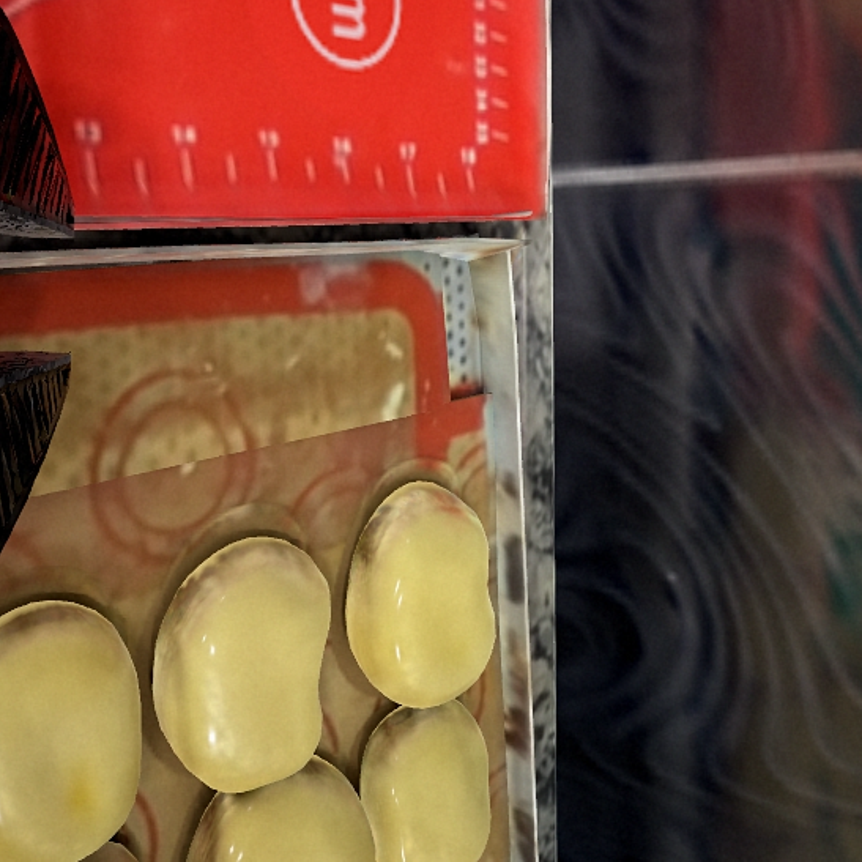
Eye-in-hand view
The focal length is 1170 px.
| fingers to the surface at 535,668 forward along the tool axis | 20.7 centimetres |
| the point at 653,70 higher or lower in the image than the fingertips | higher |
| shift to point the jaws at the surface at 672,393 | 12.0 centimetres right / 3.1 centimetres down |
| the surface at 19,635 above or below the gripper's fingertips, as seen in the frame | below |
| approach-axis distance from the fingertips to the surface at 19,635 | 4.1 centimetres |
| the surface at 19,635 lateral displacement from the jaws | 2.7 centimetres left |
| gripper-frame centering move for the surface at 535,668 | 7.4 centimetres right / 12.5 centimetres down |
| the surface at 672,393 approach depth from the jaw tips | 22.1 centimetres |
